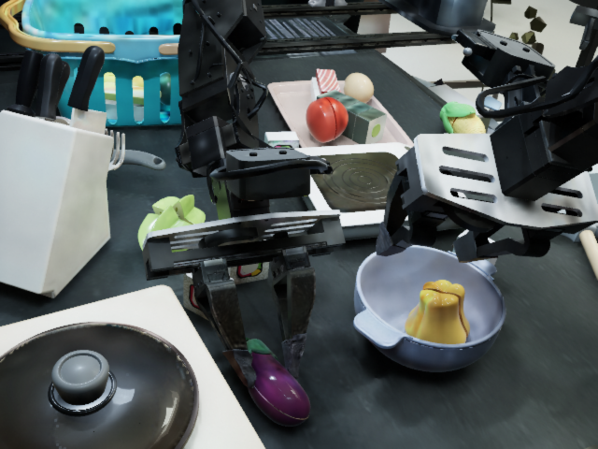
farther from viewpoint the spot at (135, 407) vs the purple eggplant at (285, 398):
purple eggplant at (285, 398)
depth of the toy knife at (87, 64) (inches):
20.3
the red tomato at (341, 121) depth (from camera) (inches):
31.4
